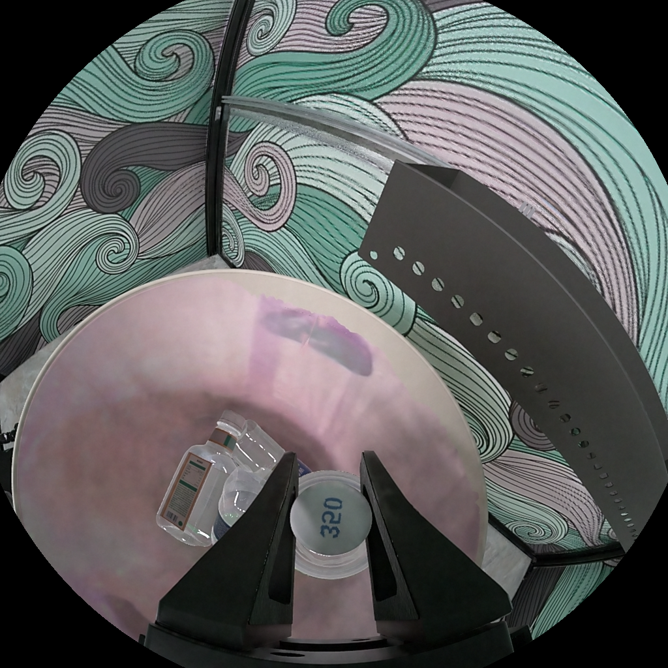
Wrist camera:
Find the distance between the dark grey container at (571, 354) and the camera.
7.9 cm.
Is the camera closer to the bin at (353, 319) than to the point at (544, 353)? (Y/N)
N.
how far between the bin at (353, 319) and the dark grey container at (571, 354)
12.9 cm.
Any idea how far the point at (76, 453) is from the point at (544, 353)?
27.8 cm.
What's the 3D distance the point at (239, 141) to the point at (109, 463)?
53.4 cm.
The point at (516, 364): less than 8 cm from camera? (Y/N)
N.
